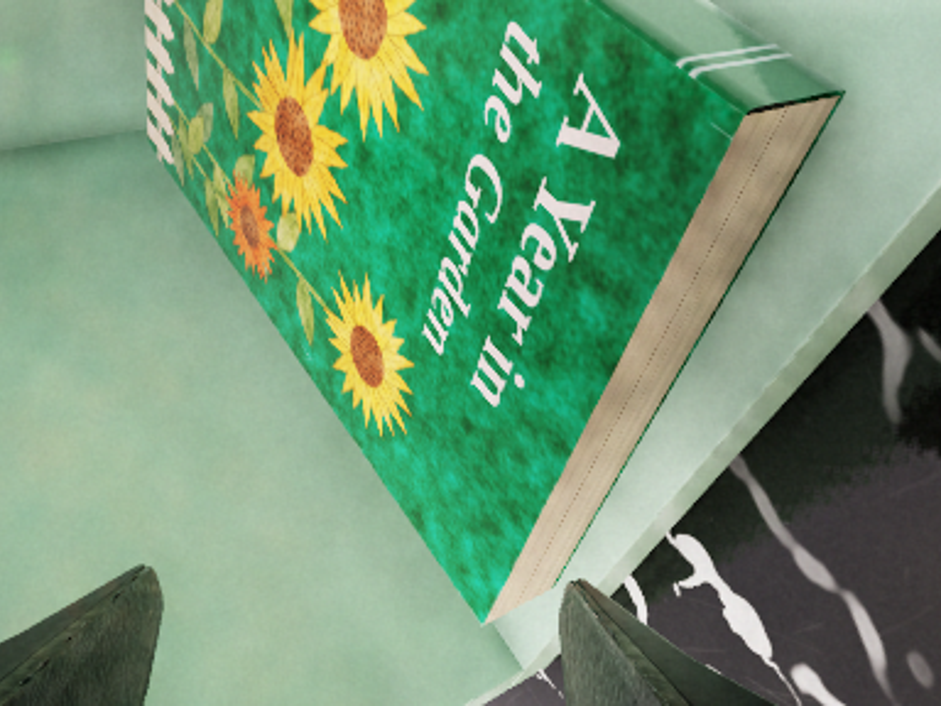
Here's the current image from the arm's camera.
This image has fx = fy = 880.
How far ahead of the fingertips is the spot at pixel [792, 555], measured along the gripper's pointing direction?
1.6 centimeters
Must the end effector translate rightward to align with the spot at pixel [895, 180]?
yes
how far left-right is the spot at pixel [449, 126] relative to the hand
right: 1.5 centimeters
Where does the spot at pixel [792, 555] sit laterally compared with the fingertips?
right: 8.1 centimeters
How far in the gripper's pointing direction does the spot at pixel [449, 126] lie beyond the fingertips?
6.0 centimeters
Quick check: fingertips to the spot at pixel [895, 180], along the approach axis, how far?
1.9 centimeters
